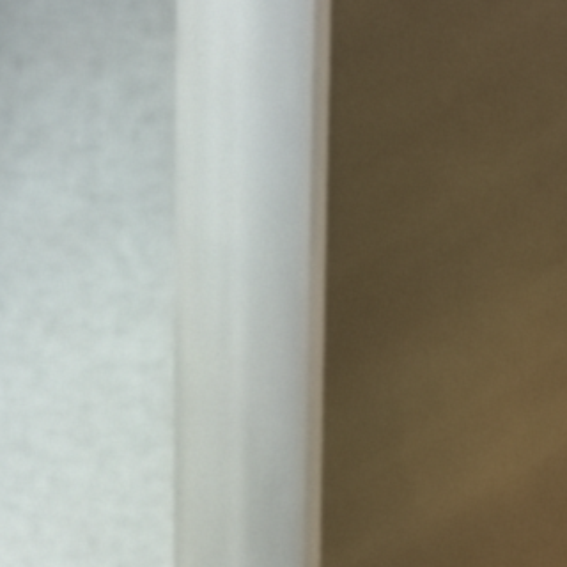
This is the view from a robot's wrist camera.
Q1. Depth check: which is nearer the camera, point (167, 452) or point (557, 489)? Tell me briefly.
A1. Between point (167, 452) and point (557, 489), the one that comes first in depth is point (167, 452).

Q2. Point (163, 247) is how far from point (167, 452)? Round it. Tell me briefly.
A2. Taking depth into account, point (167, 452) and point (163, 247) are 3 cm apart.

Q3. How far does the camera sit from point (163, 247)? Round it. Tell me briefly.
A3. Point (163, 247) has a depth from the camera of 25 cm.

Q4. Is point (165, 486) more distant from the camera than 20 cm? Answer yes or no.
A4. Yes.

Q5. Camera-wise, point (199, 247) or point (431, 183), which is closer? Tell me briefly.
A5. Between point (199, 247) and point (431, 183), the one more in the foreground is point (199, 247).

Q6. Q: distance between point (557, 489) and point (199, 247)? Round it. Tell me briefly.
A6. Taking depth into account, point (557, 489) and point (199, 247) are 30 cm apart.

Q7. How far is point (169, 537) from me, looking through this camera? Round it. Tell me briefly.
A7. The depth of point (169, 537) is 26 cm.

Q8. Now find how far point (169, 537) is from point (165, 486). Round it. Tell me briefly.
A8. The distance separating point (165, 486) and point (169, 537) is roughly 1 cm.

